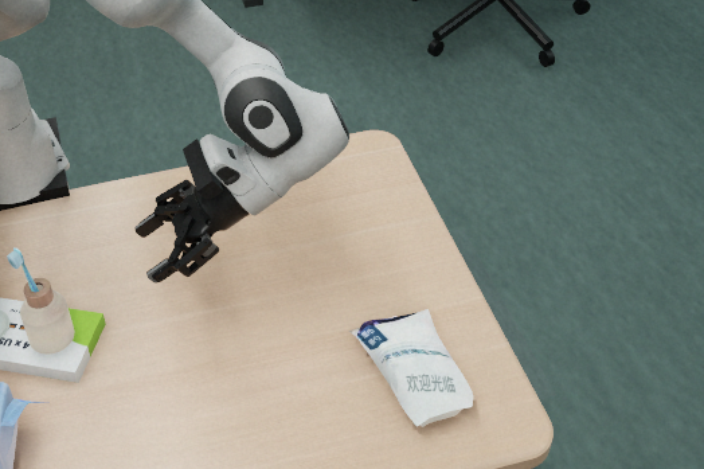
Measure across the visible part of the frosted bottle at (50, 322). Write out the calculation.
Physical size ≈ 6.3 cm
Endpoints: (25, 331), (69, 316)
Size in the image = sqrt((69 - 25)^2 + (331 - 316)^2) = 46 px
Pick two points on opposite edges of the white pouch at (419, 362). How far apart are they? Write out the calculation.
Physical size ≈ 9.7 cm
Endpoints: (386, 381), (445, 349)
Size in the image = sqrt((445 - 386)^2 + (381 - 349)^2) = 67 px
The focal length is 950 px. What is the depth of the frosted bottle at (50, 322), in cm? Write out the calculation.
Depth = focal length * physical size / size in the image = 950 * 6.3 / 46 = 130.1 cm
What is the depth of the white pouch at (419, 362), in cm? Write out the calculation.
Depth = focal length * physical size / size in the image = 950 * 9.7 / 67 = 137.5 cm
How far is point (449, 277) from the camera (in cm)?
146.3
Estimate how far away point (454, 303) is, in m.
1.423
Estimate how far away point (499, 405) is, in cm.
128.3
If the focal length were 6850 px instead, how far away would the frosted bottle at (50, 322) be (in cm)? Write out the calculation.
Depth = focal length * physical size / size in the image = 6850 * 6.3 / 46 = 938.2 cm
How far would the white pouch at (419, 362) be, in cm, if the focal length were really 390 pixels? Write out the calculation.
Depth = focal length * physical size / size in the image = 390 * 9.7 / 67 = 56.5 cm
